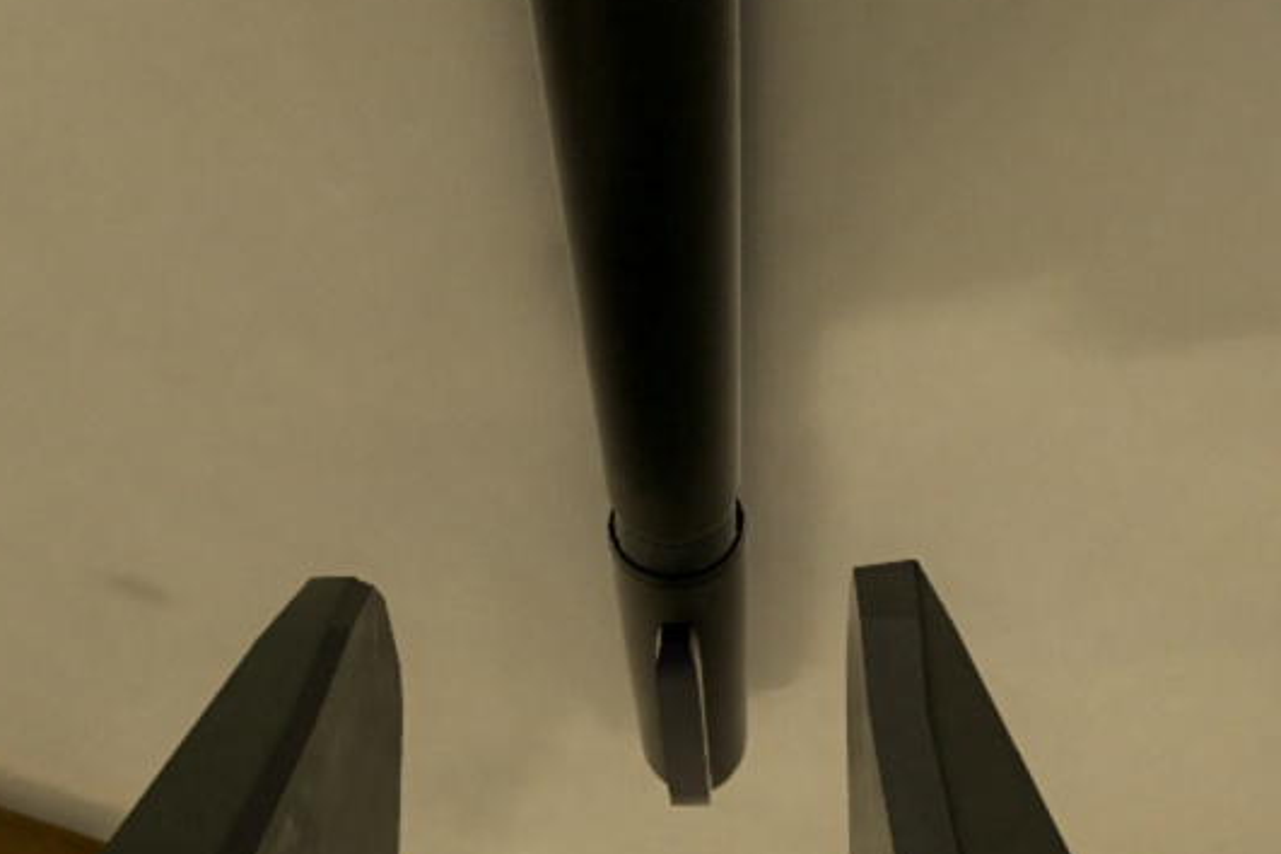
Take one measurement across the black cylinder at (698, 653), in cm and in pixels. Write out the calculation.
Actual span ≈ 1.1 cm
Edge pixels: (627, 660), (747, 649)
Span in pixels = √((747 - 627)² + (660 - 649)²) = 121 px
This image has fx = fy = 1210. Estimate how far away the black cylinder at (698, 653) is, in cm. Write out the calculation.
Depth = focal length · actual span / span in pixels = 1210 · 1.1 / 121 = 11.0 cm
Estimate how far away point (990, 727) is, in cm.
6.8
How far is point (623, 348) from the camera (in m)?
0.07
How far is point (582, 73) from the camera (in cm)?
5.9
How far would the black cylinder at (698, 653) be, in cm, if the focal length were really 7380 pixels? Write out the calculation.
Depth = focal length · actual span / span in pixels = 7380 · 1.1 / 121 = 67.1 cm
